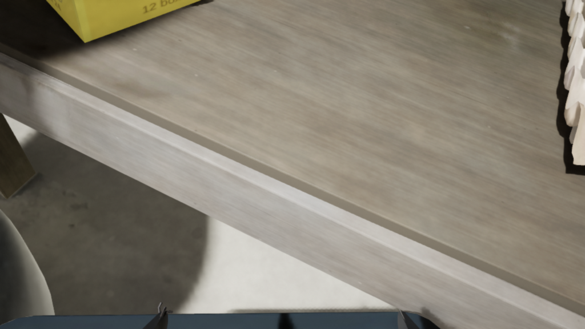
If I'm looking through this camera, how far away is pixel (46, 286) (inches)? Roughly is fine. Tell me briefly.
Pixel (46, 286) appears at a camera distance of 21 inches.
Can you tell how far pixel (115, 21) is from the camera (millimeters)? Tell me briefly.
Looking through the camera, pixel (115, 21) is about 342 millimeters away.
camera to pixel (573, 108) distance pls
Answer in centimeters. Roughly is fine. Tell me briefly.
The range from the camera to pixel (573, 108) is 32 centimeters.
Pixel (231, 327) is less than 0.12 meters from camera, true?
no
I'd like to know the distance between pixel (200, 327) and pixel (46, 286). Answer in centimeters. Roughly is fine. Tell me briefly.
The distance from pixel (200, 327) to pixel (46, 286) is 36 centimeters.
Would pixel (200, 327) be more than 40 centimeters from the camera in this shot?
no
